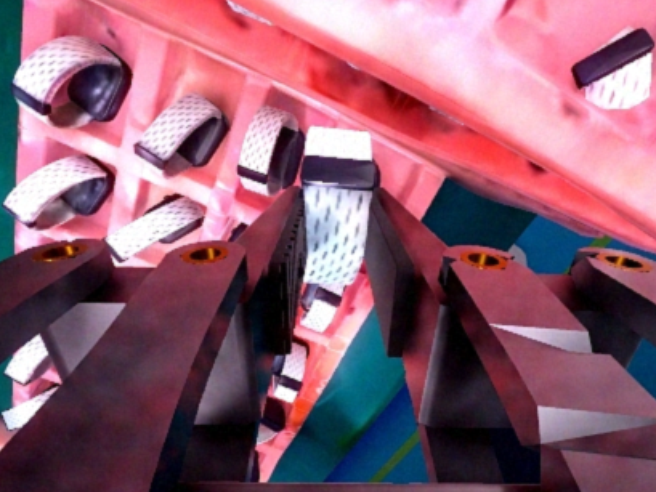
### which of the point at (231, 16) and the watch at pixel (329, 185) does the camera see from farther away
point at (231, 16)

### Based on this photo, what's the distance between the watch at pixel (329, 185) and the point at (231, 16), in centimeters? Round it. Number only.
14

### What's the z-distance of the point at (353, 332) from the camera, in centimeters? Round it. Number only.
30

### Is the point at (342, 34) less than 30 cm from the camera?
Yes

